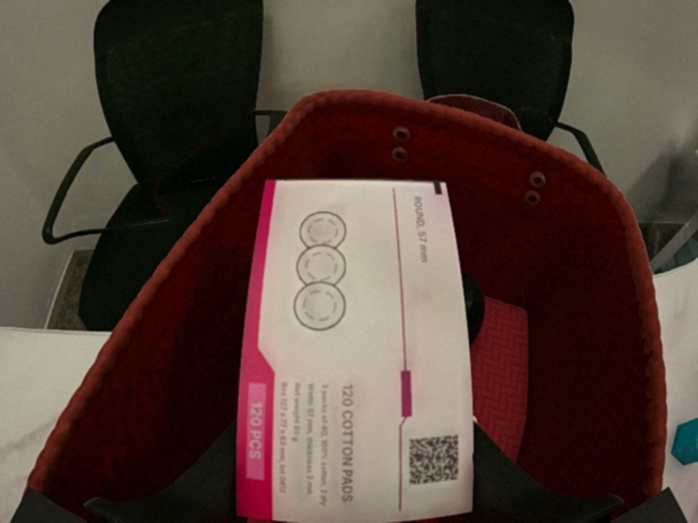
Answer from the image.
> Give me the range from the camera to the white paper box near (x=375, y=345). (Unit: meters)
0.100
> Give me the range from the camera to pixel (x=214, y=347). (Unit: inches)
6.8
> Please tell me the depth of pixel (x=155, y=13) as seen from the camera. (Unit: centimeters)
46.0
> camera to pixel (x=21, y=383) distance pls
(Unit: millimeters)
214
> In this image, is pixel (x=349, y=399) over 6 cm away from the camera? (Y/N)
Y
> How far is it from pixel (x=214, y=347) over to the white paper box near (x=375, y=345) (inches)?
4.6
